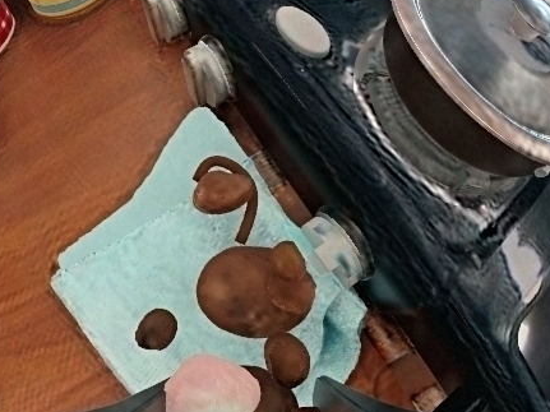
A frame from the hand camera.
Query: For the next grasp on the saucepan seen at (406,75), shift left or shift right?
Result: right
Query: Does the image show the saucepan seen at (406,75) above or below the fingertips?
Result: above
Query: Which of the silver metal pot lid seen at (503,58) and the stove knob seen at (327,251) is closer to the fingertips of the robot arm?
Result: stove knob
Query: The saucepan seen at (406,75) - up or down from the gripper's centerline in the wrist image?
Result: up
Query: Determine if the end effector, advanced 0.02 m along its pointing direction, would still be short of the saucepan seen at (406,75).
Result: yep
